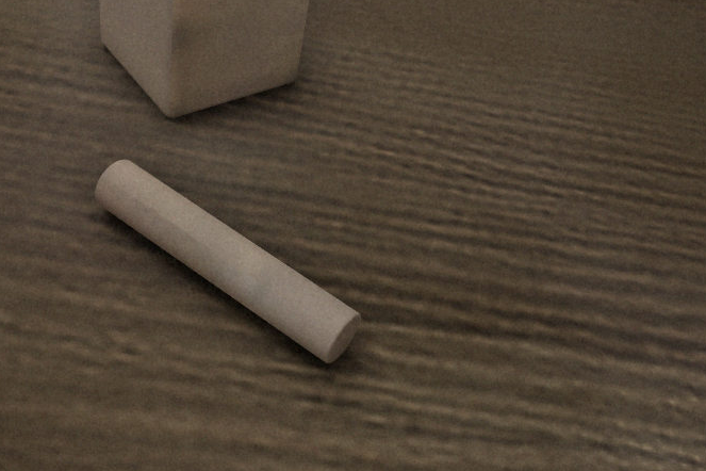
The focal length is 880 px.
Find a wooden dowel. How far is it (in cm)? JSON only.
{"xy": [149, 211], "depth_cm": 13.8}
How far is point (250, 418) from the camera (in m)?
0.125
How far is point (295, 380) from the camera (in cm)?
13.0
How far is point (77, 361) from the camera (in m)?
0.127
